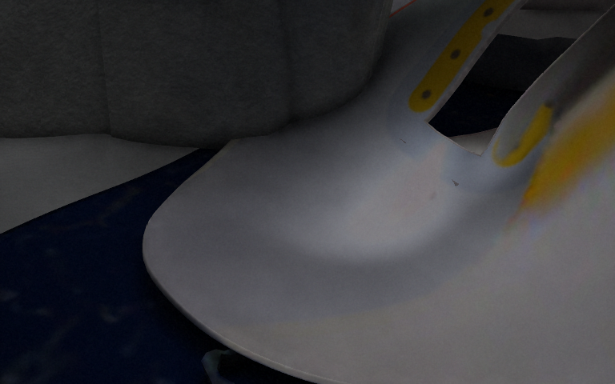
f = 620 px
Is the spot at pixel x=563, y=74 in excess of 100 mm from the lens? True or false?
true
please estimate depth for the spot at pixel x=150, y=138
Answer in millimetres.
301
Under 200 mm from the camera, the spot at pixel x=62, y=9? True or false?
false
